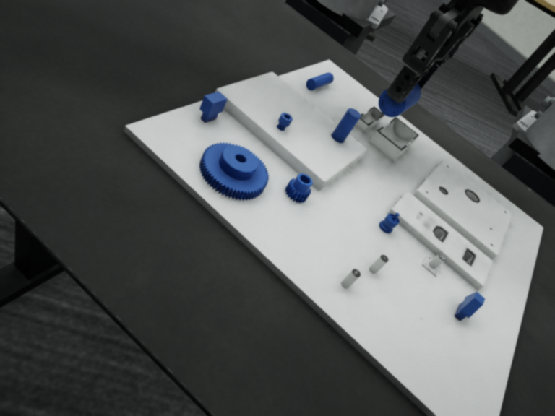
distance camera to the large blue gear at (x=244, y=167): 0.376 m.
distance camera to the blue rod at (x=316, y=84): 0.560 m.
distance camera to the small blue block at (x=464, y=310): 0.384 m.
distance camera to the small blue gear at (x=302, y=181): 0.409 m.
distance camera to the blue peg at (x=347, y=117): 0.463 m.
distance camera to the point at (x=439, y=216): 0.493 m.
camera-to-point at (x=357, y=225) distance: 0.421 m.
